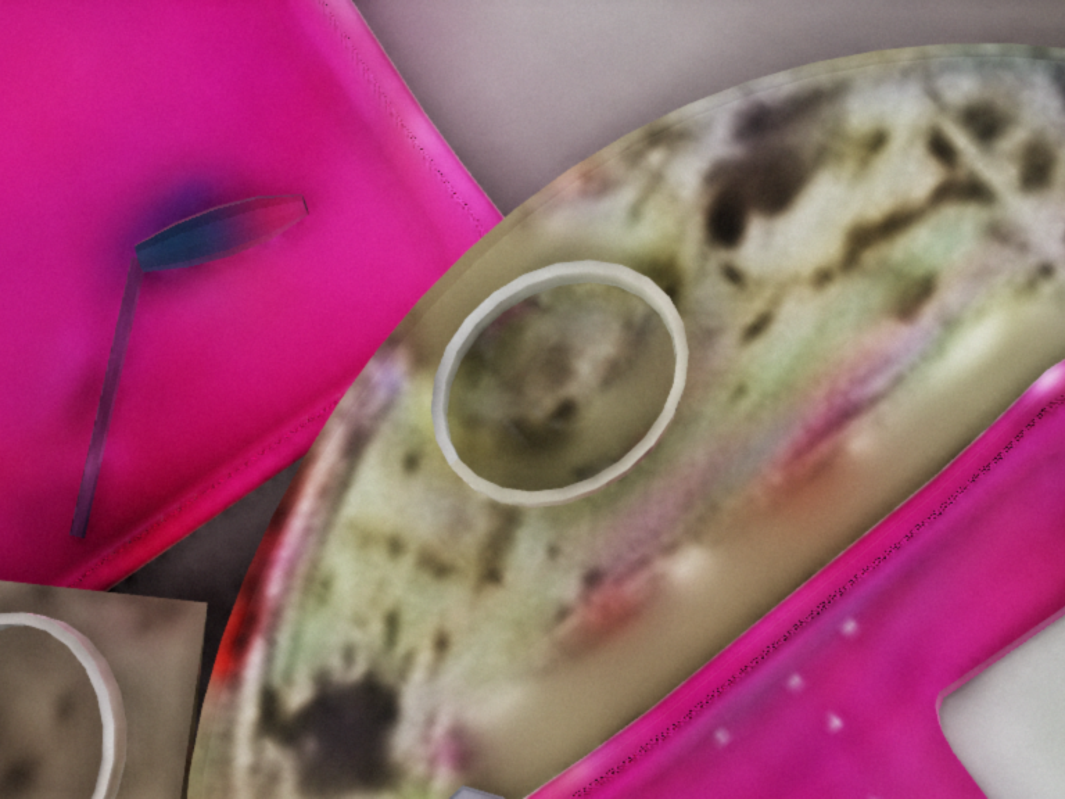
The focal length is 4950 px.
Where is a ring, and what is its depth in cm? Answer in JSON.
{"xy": [477, 321], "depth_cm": 61.9}
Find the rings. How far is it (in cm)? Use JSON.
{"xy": [108, 715], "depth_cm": 63.2}
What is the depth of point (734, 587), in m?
0.64
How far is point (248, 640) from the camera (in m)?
0.63
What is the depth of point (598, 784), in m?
0.60
